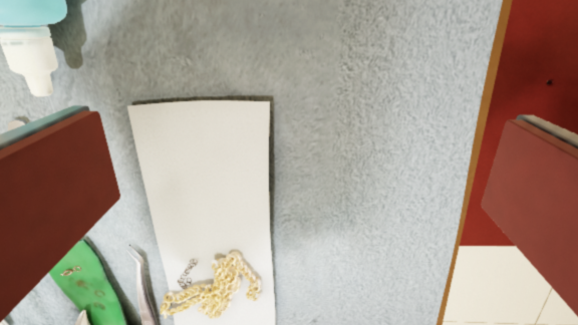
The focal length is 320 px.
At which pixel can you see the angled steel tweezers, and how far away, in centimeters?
[149, 318], 23.3 centimeters

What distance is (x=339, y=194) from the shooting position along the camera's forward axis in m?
0.190

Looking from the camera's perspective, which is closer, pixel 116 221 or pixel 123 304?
pixel 116 221

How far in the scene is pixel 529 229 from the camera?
0.063 meters

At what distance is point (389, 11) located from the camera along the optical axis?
5.81 inches

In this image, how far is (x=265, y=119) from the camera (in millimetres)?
168

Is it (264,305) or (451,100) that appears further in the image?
(264,305)

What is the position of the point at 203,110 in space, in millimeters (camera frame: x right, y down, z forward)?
(-45, -27, 171)

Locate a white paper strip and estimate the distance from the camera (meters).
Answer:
[214,158], 0.180 meters

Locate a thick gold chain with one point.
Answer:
(228, 277)

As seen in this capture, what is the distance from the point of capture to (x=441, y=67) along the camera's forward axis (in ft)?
0.514

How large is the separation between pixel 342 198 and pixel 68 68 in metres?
0.161

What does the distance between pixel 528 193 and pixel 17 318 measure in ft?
1.070

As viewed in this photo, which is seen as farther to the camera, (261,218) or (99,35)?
(261,218)

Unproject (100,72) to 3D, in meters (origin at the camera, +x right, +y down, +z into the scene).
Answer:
(-0.096, -0.046, 0.166)

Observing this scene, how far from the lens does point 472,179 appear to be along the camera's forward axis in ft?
0.618

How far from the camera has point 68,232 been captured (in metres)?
0.066

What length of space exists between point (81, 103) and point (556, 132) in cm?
19.9

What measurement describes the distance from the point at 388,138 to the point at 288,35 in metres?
0.076

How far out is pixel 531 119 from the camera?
6.7cm
